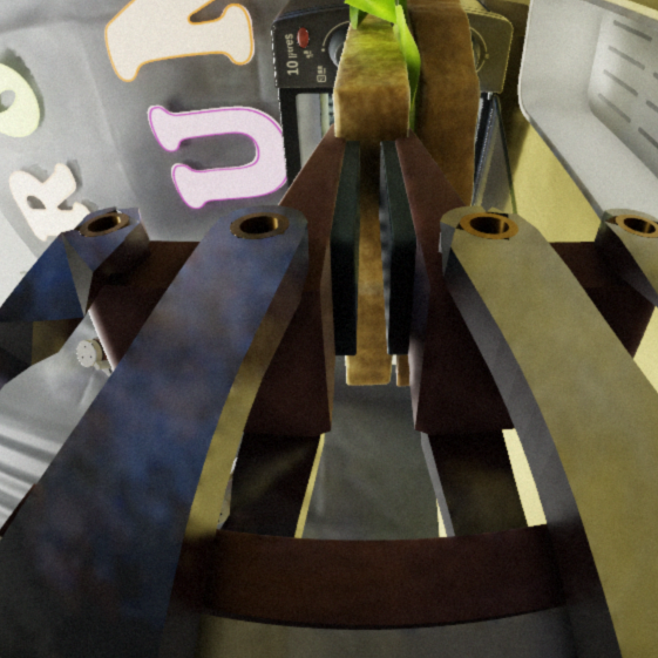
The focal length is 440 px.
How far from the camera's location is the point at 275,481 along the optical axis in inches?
2.01

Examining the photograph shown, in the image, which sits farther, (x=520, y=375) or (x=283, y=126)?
(x=283, y=126)

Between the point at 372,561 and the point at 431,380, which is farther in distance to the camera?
the point at 431,380

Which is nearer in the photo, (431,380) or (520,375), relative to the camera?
(520,375)

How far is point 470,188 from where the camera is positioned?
10.7cm

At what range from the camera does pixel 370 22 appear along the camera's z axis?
0.442 feet

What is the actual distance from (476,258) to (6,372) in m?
0.04

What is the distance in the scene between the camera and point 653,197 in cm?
13.1

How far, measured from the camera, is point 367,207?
0.332ft

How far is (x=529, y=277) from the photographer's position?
32mm

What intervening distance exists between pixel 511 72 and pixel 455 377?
0.38 m

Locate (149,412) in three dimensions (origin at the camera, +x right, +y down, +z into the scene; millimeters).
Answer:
(-10, 5, 24)

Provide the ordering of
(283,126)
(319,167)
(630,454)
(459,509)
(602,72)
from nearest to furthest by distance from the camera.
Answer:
(630,454)
(459,509)
(319,167)
(602,72)
(283,126)

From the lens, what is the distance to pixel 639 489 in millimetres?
17

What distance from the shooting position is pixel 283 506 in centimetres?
4.8

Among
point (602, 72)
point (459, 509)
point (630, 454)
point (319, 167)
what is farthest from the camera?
point (602, 72)

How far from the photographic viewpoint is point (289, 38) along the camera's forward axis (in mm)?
260

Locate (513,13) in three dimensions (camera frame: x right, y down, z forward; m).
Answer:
(0.140, -0.236, 0.247)

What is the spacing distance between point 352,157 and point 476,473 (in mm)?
58

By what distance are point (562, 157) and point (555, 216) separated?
0.13 metres

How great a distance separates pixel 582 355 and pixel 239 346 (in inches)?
0.87

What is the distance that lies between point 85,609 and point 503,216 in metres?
0.05

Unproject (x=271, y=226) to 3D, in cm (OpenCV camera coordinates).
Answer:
(-0.6, -1.0, 4.4)
